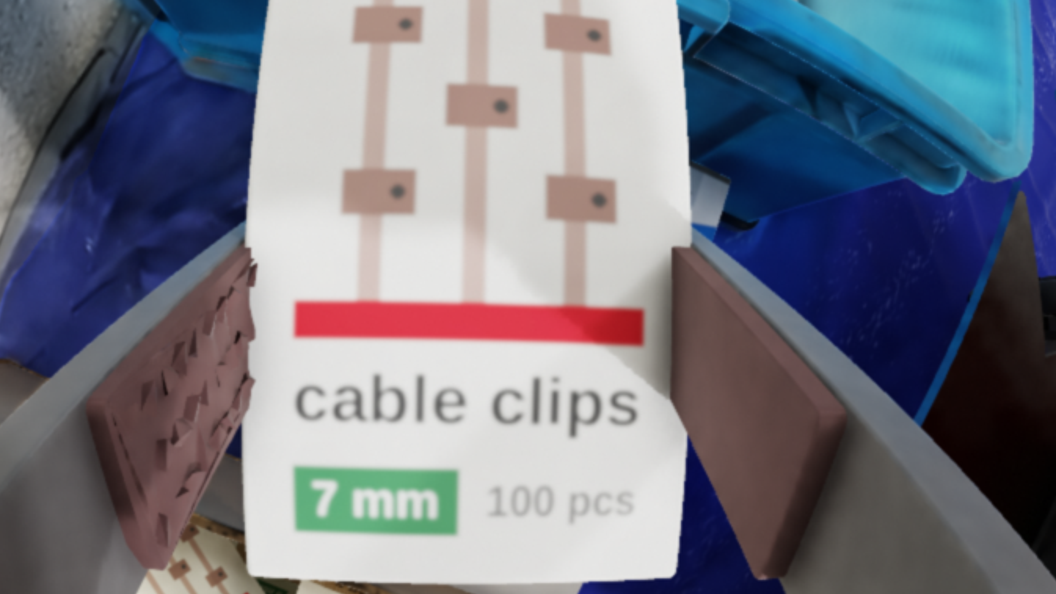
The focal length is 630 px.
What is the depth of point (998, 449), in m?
0.27
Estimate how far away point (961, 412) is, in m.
0.27
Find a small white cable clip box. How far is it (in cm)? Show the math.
Position in the image: (419, 134)
Edges: (257, 267), (671, 274)
Apparent size = √((671 − 257)² + (274 − 267)²) = 414 px
Actual size ≈ 5.6 cm
Depth = focal length × actual size ÷ apparent size = 630 × 5.6 ÷ 414 = 8.5 cm
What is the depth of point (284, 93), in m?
0.08
